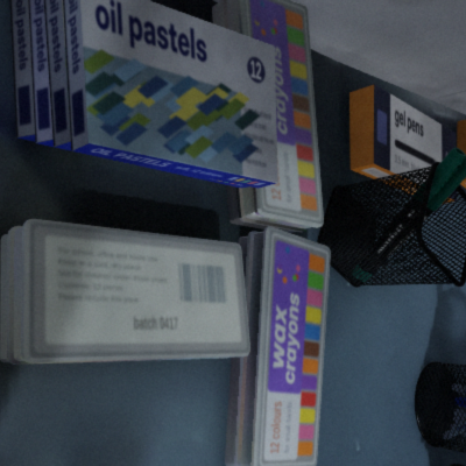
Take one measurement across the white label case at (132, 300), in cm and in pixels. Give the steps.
True size: about 7.6 cm
Edge pixels: (132, 230), (132, 359)
Size in the image = 359 - 230 = 129 px
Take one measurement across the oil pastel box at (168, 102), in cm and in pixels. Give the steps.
True size: about 9.5 cm
Edge pixels: (155, 167), (186, 14)
Size in the image = sqrt((186 - 155)^2 + (167 - 14)^2) = 156 px
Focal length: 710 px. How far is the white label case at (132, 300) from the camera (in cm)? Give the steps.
Depth = focal length * true size / size in the image = 710 * 7.6 / 129 = 41.8 cm
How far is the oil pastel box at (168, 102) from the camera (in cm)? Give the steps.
Depth = focal length * true size / size in the image = 710 * 9.5 / 156 = 43.2 cm
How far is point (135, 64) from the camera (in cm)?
39.3
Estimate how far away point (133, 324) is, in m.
0.417
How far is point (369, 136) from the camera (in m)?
0.640
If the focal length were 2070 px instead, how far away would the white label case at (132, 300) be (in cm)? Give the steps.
Depth = focal length * true size / size in the image = 2070 * 7.6 / 129 = 122.0 cm
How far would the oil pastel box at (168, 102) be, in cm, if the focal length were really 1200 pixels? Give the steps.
Depth = focal length * true size / size in the image = 1200 * 9.5 / 156 = 73.1 cm
